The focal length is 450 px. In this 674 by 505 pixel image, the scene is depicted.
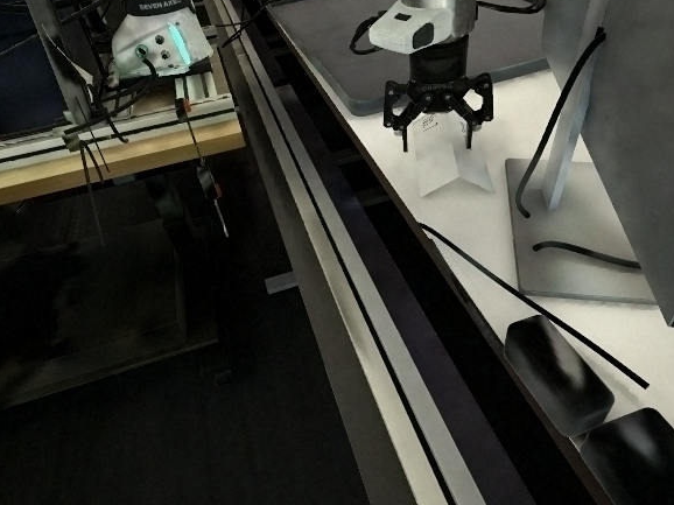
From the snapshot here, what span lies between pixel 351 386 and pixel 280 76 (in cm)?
142.1

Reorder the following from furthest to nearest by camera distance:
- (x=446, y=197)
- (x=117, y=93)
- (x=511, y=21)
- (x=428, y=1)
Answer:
(x=511, y=21)
(x=117, y=93)
(x=446, y=197)
(x=428, y=1)

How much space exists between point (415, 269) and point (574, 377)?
1.18 meters

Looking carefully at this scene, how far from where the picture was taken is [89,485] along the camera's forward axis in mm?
1142

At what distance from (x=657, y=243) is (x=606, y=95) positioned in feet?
0.50

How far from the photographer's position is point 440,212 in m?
0.59

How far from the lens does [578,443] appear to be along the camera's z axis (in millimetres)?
361

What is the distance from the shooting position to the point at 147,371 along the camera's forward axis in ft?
4.47

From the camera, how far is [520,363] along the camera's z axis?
387mm

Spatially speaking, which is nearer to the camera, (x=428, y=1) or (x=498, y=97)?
(x=428, y=1)

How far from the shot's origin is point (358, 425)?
22.74 inches

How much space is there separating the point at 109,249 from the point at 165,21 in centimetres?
79.8

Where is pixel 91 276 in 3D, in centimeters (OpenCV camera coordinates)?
(-72.4, 7.2, 135.8)

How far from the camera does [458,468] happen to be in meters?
0.50

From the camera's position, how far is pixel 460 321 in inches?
53.18

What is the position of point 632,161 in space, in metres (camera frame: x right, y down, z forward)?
(0.239, -0.074, 0.356)

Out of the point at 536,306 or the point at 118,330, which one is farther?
the point at 118,330
